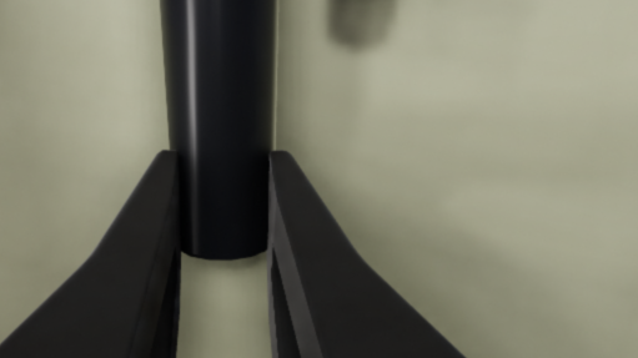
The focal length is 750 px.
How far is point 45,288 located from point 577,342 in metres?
0.09

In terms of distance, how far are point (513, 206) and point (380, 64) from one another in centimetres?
3.1

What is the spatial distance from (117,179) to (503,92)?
2.58 inches

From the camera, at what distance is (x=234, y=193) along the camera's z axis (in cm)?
11.1

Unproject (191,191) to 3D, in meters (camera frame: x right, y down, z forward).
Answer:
(-0.019, 0.002, 0.112)

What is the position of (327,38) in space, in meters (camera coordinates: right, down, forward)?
(0.001, -0.023, 0.120)

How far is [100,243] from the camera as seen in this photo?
0.09 metres

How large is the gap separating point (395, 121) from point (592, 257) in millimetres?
37

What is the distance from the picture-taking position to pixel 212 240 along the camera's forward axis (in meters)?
0.11

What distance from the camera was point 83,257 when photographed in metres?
0.13

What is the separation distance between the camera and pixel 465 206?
4.93 inches

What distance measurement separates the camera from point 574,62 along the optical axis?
0.387 feet

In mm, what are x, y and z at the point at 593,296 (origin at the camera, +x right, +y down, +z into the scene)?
(43, 18, 127)

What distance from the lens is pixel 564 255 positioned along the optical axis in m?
0.13

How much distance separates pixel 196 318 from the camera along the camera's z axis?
0.13 meters

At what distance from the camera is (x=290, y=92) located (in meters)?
0.12

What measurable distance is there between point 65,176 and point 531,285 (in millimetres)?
81

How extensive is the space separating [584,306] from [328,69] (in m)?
0.06
